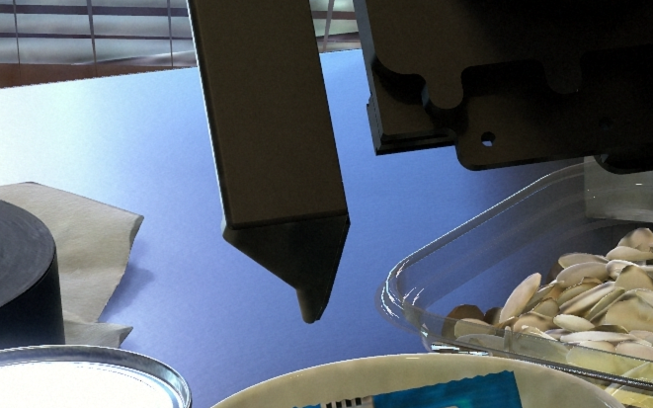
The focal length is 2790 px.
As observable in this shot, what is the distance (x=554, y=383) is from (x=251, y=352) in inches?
8.59

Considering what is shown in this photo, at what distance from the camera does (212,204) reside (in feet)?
3.417

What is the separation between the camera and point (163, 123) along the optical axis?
1.139m

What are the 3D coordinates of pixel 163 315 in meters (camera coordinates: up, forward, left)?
(-0.038, 0.938, 0.055)

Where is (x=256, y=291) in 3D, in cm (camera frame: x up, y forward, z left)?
(-3.0, 95.3, 2.4)

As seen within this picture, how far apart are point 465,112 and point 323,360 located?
0.442 meters

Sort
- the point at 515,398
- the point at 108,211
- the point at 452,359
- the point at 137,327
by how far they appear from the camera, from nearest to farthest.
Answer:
the point at 515,398
the point at 452,359
the point at 137,327
the point at 108,211

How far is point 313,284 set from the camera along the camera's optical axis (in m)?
0.509

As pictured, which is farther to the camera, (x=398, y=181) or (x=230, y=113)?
(x=398, y=181)

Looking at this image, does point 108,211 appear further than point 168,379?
Yes

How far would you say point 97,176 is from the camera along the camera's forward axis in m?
1.082

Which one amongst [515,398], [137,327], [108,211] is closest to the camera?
[515,398]

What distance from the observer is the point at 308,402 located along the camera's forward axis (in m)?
0.714

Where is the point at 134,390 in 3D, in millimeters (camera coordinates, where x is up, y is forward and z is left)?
(-49, 728, 50)

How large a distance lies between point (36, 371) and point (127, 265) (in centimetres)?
24.3

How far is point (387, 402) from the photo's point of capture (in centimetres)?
61.2

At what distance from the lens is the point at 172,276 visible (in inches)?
38.30

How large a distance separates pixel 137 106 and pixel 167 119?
2.5cm

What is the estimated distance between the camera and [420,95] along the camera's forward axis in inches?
17.92

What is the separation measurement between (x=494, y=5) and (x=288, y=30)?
3.9 centimetres

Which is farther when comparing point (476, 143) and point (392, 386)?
point (392, 386)

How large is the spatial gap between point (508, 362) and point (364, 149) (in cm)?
38.8

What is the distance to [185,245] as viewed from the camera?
3.285 ft
